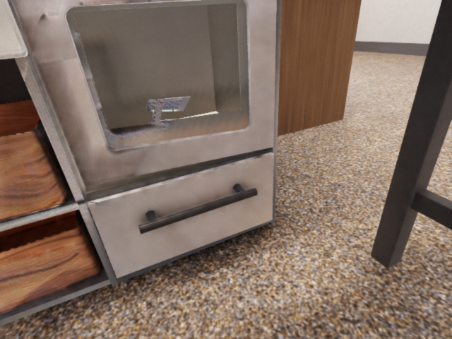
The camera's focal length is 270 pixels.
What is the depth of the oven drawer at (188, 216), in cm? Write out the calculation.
True size ≈ 31.2 cm
Edges: (101, 240), (273, 193)
Apparent size = sqrt((273 - 101)^2 + (240 - 193)^2) = 178 px
Depth = focal length * true size / apparent size = 270 * 31.2 / 178 = 47.3 cm
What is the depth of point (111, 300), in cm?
44.4
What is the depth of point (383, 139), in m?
0.92
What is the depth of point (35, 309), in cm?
42.2
